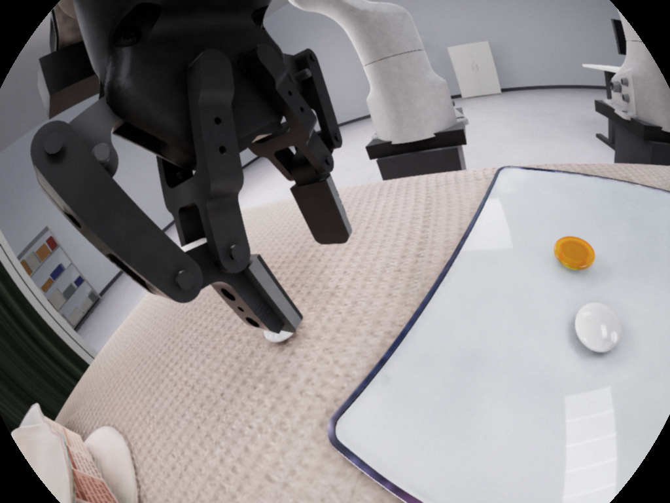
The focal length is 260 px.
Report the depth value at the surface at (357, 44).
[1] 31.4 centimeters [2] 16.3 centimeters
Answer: [1]
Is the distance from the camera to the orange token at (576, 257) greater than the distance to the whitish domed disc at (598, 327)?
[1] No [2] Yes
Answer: [2]
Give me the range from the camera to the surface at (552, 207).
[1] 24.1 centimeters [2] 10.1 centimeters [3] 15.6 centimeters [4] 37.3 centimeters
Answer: [3]
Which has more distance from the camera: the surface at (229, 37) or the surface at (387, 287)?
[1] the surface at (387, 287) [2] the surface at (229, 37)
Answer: [1]
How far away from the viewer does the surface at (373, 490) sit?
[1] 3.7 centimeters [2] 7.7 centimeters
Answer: [2]
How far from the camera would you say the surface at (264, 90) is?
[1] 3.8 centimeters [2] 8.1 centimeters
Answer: [2]
